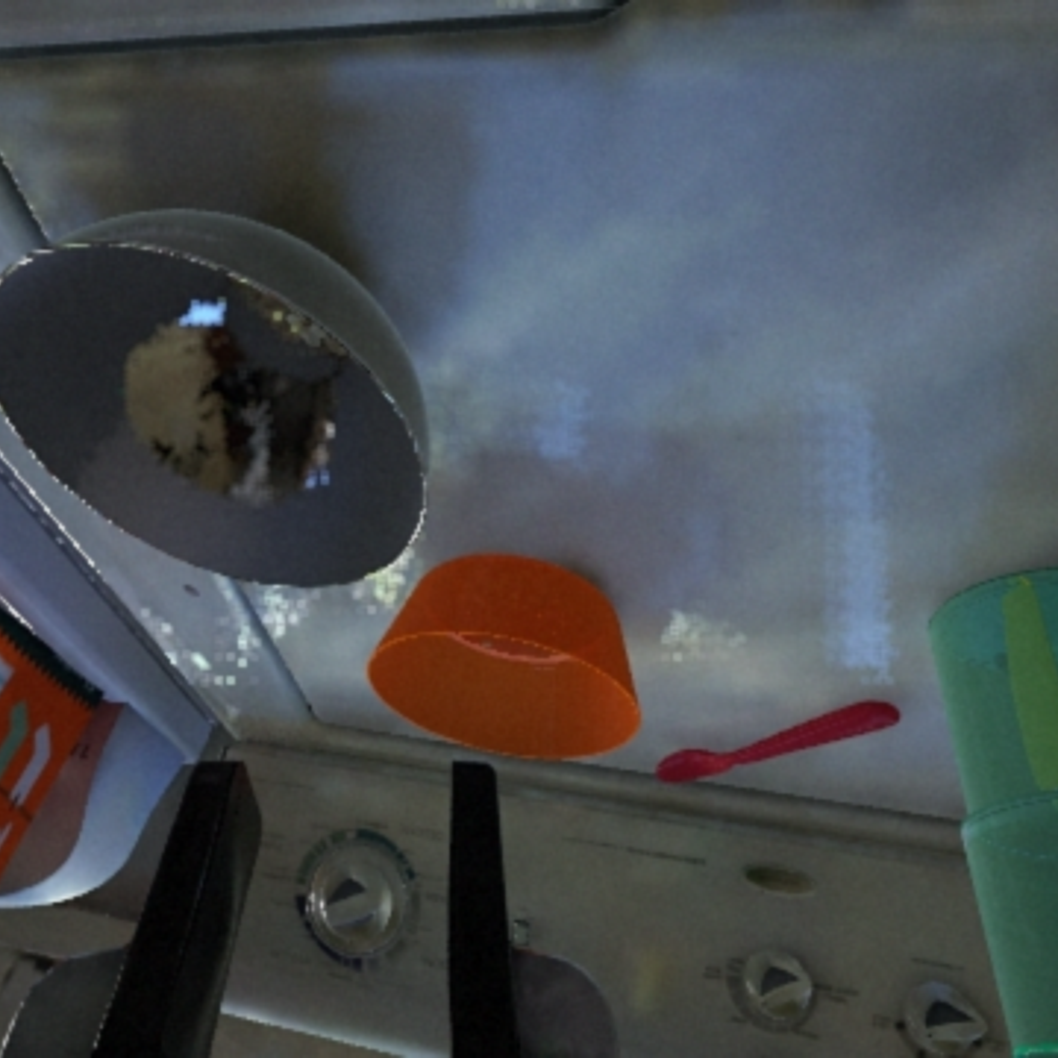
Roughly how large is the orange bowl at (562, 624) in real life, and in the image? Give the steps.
True size ≈ 9.9 cm
Opposite edges: (391, 624), (634, 685)
Size in pixels = √((634 − 391)² + (685 − 624)²) = 251 px
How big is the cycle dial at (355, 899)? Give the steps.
True size ≈ 6.8 cm
Opposite edges: (312, 899), (405, 899)
Size in pixels = 405 − 312 = 93 px
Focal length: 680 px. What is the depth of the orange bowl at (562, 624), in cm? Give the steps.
Distance = focal length × true size ÷ size in pixels = 680 × 9.9 ÷ 251 = 26.8 cm
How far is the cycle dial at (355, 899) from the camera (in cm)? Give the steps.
Distance = focal length × true size ÷ size in pixels = 680 × 6.8 ÷ 93 = 49.7 cm
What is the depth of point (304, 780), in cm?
52.0
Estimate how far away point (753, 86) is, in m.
0.149
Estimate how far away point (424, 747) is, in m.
0.509
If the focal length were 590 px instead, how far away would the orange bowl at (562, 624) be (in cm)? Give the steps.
Distance = focal length × true size ÷ size in pixels = 590 × 9.9 ÷ 251 = 23.3 cm
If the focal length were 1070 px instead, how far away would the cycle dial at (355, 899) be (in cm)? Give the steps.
Distance = focal length × true size ÷ size in pixels = 1070 × 6.8 ÷ 93 = 78.2 cm
